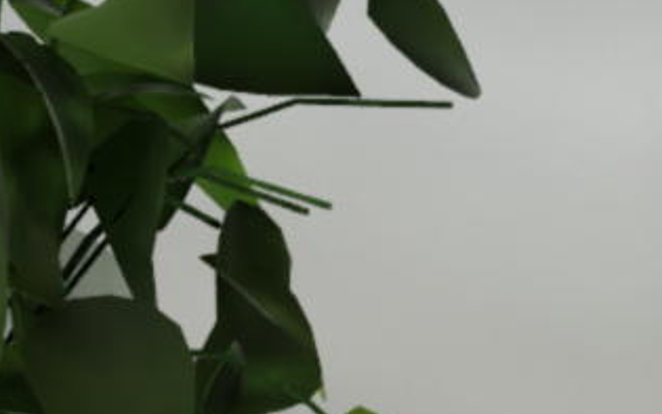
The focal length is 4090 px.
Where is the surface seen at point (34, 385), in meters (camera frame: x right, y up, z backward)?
(-0.074, -0.045, -1.024)

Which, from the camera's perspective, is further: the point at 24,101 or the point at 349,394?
the point at 349,394

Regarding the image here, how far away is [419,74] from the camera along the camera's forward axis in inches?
59.58

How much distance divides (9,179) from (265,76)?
0.108m

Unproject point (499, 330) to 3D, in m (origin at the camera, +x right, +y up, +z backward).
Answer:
(0.057, -0.042, -1.389)

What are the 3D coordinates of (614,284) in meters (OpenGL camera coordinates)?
(0.098, -0.027, -1.413)

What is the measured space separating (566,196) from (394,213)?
63mm

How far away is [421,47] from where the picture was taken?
112.6cm

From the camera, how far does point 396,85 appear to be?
1.507m

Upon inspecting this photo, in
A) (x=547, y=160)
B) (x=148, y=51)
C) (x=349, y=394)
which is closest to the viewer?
(x=148, y=51)

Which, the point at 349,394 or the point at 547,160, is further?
the point at 547,160

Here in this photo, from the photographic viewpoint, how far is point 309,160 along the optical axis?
1.465 m

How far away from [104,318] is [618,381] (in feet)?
1.184

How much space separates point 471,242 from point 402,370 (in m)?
0.078

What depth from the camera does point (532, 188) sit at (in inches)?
57.38

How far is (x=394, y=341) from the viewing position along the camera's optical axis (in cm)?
138.1

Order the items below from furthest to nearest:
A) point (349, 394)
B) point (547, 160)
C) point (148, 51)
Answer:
point (547, 160) → point (349, 394) → point (148, 51)

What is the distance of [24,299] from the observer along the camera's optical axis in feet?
3.744

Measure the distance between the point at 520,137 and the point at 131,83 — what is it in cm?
36.1

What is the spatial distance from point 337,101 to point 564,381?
9.57 inches

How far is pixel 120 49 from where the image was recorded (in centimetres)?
104.1

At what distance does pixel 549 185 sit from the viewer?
145.9 centimetres
